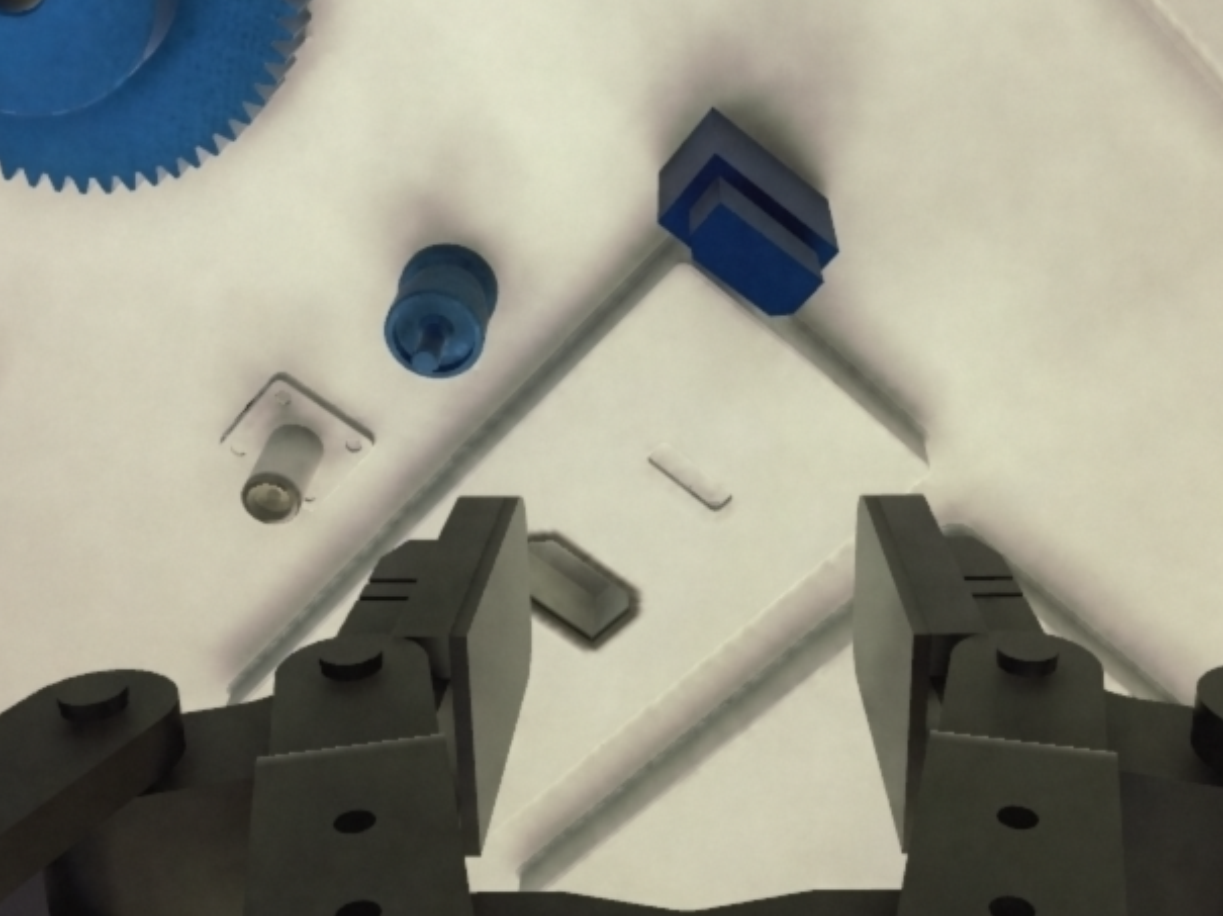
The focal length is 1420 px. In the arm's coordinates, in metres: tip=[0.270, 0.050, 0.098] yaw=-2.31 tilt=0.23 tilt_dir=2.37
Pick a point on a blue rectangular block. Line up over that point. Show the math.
Blue rectangular block: pixel (738, 219)
Where the gripper would land: (695, 359)
Offset right in the picture ≈ 0.005 m
Offset up in the picture ≈ 0.029 m
Picture right, in the arm's axes = (cos(yaw), sin(yaw)) = (cos(-2.31), sin(-2.31)) = (-0.674, -0.739)
Picture up, in the arm's axes = (-sin(yaw), cos(yaw)) = (0.739, -0.674)
Move = offset right × picture right + offset up × picture up = 0.005 × (-0.674, -0.739) + 0.029 × (0.739, -0.674) = (0.018, -0.023) m
Goal = tip + move = (0.270, 0.050) + (0.018, -0.023) = (0.288, 0.027) m
Length of the move = √(0.018² + (-0.023)²) = 0.029 m
Already lined up (within 0.02 m)? 0.029 ≥ 0.02, so no
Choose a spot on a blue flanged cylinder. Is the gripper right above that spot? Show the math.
Blue flanged cylinder: pixel (417, 330)
Where the gripper would land: (695, 359)
Offset right in the picture ≈ -0.038 m
Offset up in the picture ≈ 0.007 m
Picture right, in the arm's axes = (cos(yaw), sin(yaw)) = (cos(-2.31), sin(-2.31)) = (-0.674, -0.739)
Picture up, in the arm's axes = (-sin(yaw), cos(yaw)) = (0.739, -0.674)
Move = offset right × picture right + offset up × picture up = -0.038 × (-0.674, -0.739) + 0.007 × (0.739, -0.674) = (0.031, 0.023) m
Goal = tip + move = (0.270, 0.050) + (0.031, 0.023) = (0.301, 0.073) m
Length of the move = √(0.031² + 0.023²) = 0.039 m
Lined up (within 0.02 m)? 0.039 ≥ 0.02, so no
